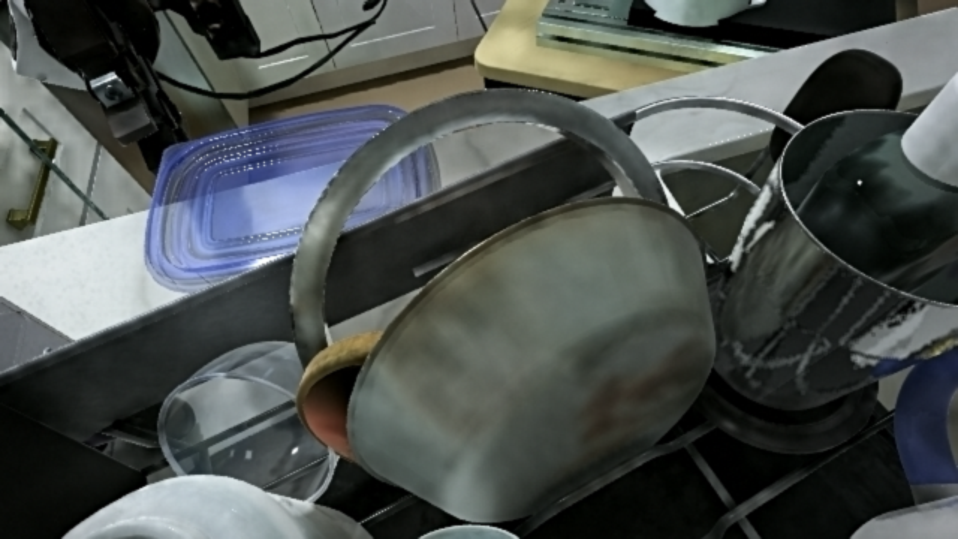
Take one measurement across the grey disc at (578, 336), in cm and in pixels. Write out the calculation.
Real span ≈ 12.4 cm
Edges: (360, 464), (706, 262)
Span in pixels = √((706 - 360)² + (464 - 262)²) = 401 px
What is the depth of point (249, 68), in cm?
170.6
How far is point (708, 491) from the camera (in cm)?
23.7
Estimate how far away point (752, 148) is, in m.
0.383
